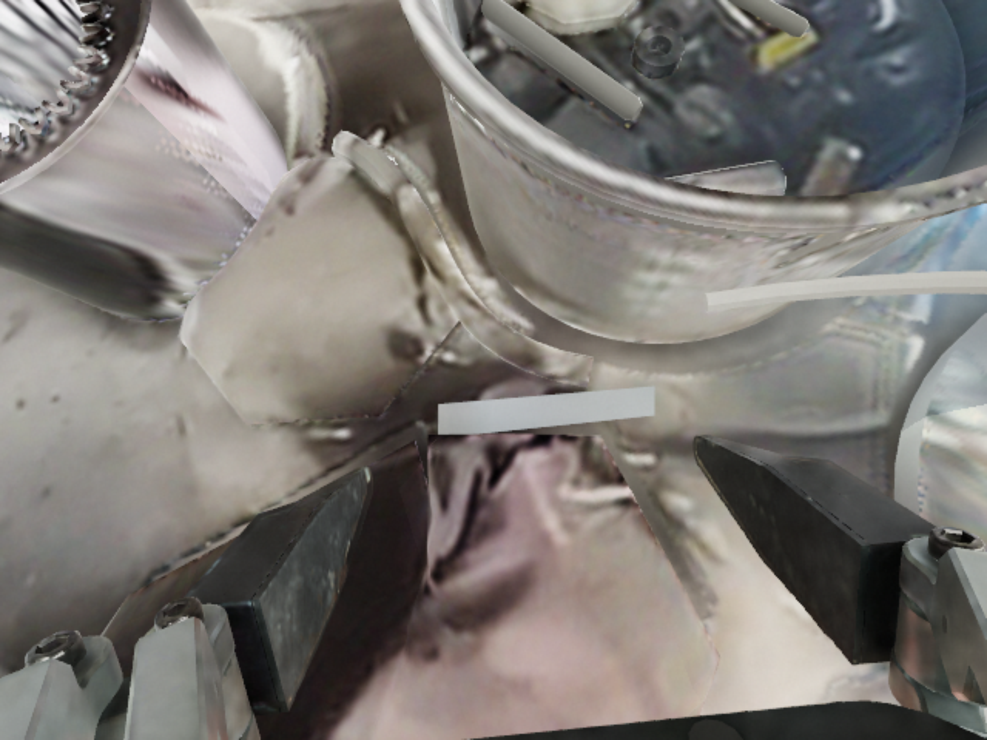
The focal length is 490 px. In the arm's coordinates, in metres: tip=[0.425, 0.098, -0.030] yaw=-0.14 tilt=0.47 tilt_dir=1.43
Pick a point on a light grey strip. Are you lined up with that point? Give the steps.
Light grey strip: pixel (451, 415)
Where the gripper would land: (527, 456)
Offset right in the image ≈ -0.026 m
Offset up in the image ≈ 0.019 m
Image right, in the arm's axes = (cos(yaw), sin(yaw)) = (cos(-0.14), sin(-0.14)) = (0.990, -0.140)
Image up, in the arm's axes = (-sin(yaw), cos(yaw)) = (0.140, 0.990)
Move = offset right × image right + offset up × image up = -0.026 × (0.990, -0.140) + 0.019 × (0.140, 0.990) = (-0.023, 0.022) m
New position = tip + move = (0.425, 0.098) + (-0.023, 0.022) = (0.402, 0.120) m
Distance to move = √((-0.023)² + 0.022²) = 0.032 m
Lined up (within 0.02 m)? 0.032 ≥ 0.02, so no
